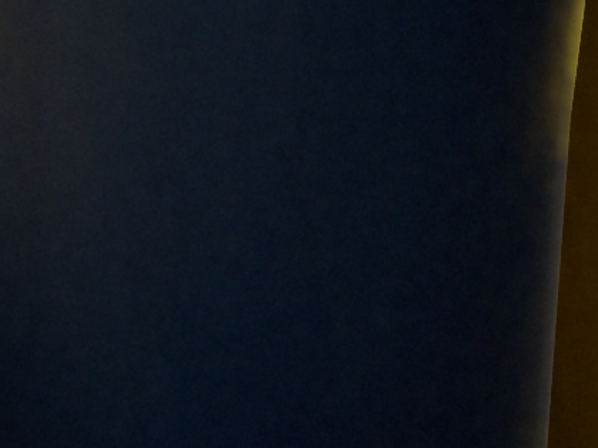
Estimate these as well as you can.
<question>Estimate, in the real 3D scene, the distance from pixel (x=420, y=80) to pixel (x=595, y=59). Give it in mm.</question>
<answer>20 mm</answer>
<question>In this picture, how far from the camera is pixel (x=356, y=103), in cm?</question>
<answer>4.0 cm</answer>
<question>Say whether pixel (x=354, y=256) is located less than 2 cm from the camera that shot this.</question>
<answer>no</answer>
